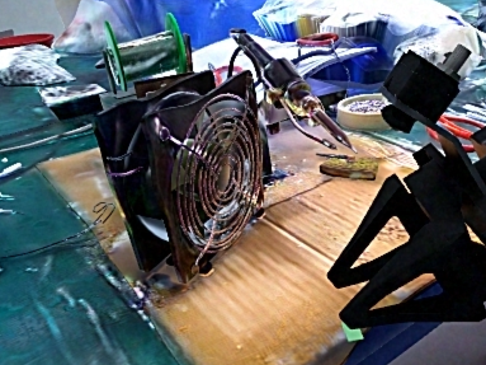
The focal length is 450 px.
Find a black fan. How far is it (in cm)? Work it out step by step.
Location: (182, 181)
Edges: (165, 85), (223, 249)
Apparent size = √((223 − 165)² + (249 − 85)²) = 174 px
Physical size ≈ 13.2 cm
Distance = focal length × physical size / apparent size = 450 × 13.2 / 174 = 34.1 cm
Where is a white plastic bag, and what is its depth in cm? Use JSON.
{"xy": [316, 12], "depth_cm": 80.6}
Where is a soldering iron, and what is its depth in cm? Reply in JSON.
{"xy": [287, 89], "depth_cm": 37.3}
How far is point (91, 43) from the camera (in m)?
1.139
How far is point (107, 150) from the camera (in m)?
0.293
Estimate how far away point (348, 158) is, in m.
0.514
